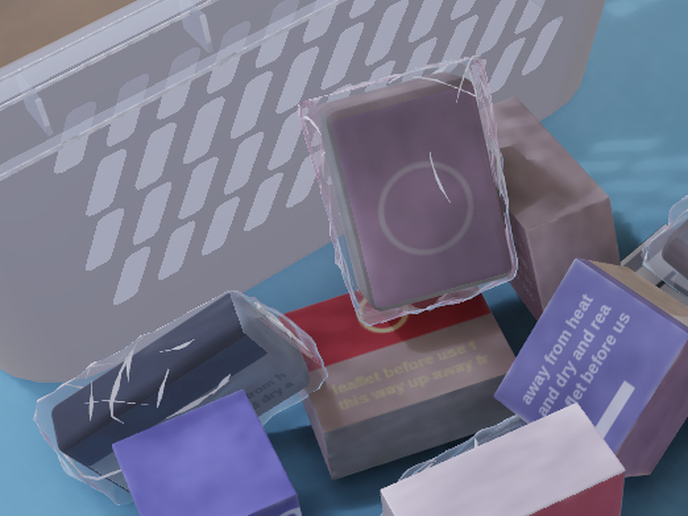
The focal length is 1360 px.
Tell me how wide the mauve packet at pixel (434, 147) is. Give it in cm. A rough figure will do.
5 centimetres
What depth does the camera see the mauve packet at pixel (434, 147) at (cm)? A rough figure will do.
35 centimetres
